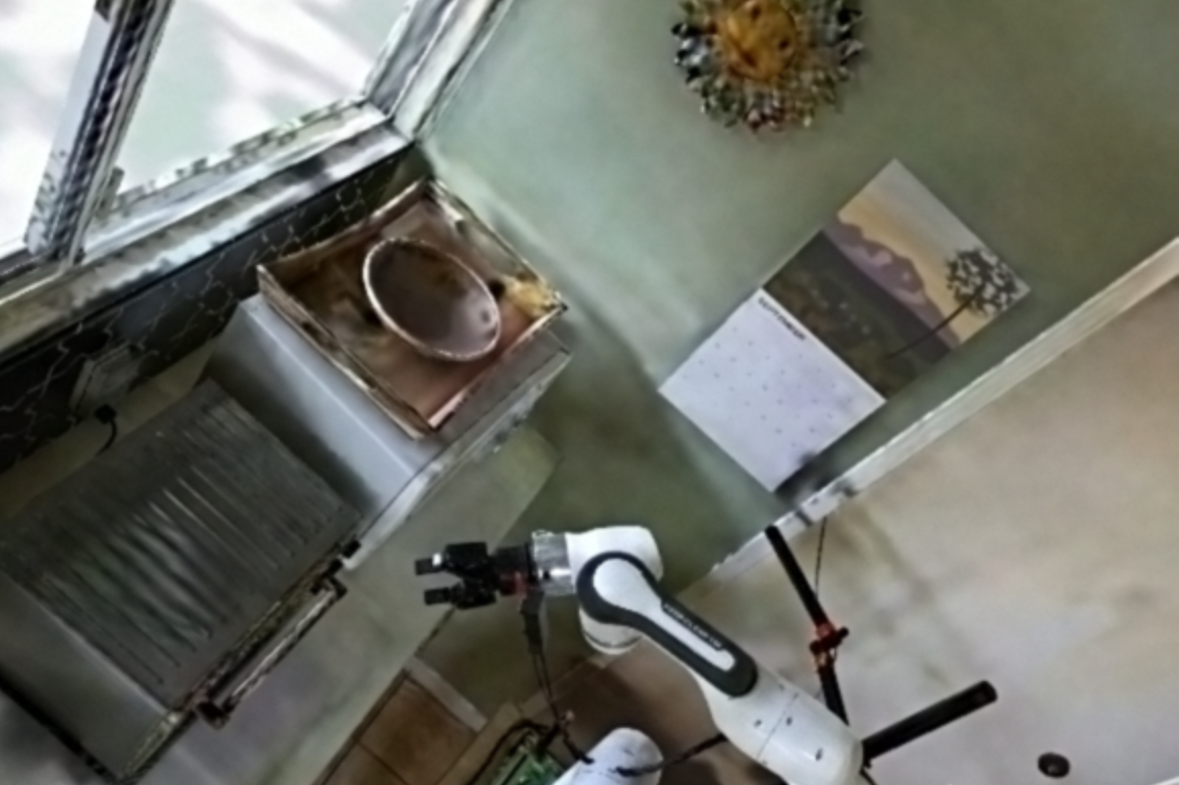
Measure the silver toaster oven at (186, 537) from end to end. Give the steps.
True size ≈ 48.5 cm
Edges: (26, 711), (277, 439)
Size in pixels = √((277 - 26)² + (711 - 439)²) = 370 px
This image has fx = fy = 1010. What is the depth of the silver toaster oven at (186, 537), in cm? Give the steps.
Depth = focal length · true size / size in pixels = 1010 · 48.5 / 370 = 132.4 cm
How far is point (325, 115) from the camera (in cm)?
183.3
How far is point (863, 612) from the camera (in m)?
2.05
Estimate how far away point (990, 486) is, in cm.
179.8
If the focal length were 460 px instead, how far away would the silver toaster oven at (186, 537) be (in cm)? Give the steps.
Depth = focal length · true size / size in pixels = 460 · 48.5 / 370 = 60.3 cm
